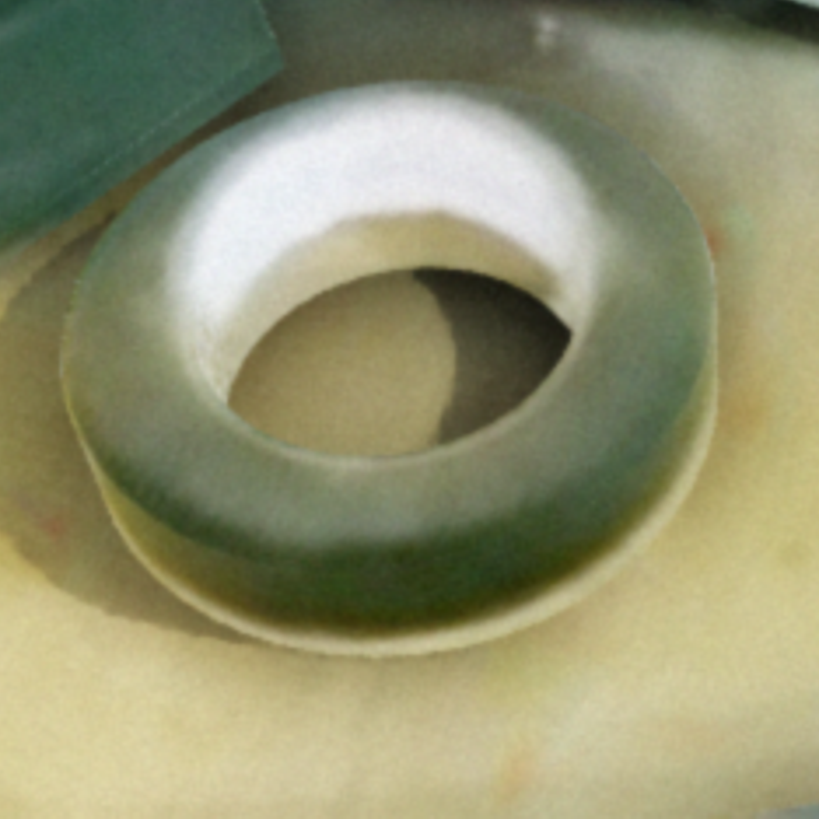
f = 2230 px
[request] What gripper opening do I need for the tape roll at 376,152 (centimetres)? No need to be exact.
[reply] 7 cm
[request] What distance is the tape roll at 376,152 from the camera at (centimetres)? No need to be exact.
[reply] 24 cm
